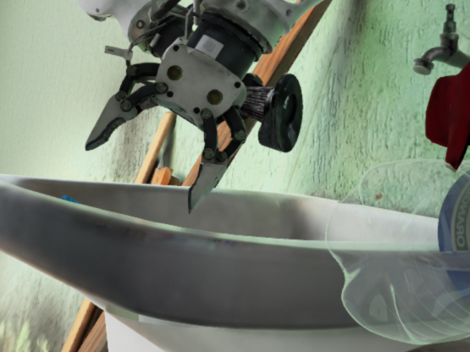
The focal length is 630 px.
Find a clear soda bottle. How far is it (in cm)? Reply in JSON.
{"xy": [435, 276], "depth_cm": 28.0}
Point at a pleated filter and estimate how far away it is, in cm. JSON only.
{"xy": [279, 110], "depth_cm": 73.0}
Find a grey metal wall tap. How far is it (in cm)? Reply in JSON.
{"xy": [449, 37], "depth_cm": 66.1}
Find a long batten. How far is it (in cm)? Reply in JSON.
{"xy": [163, 134], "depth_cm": 129.3}
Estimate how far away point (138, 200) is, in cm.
75.5
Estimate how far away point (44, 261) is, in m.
0.382
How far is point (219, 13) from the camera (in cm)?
52.0
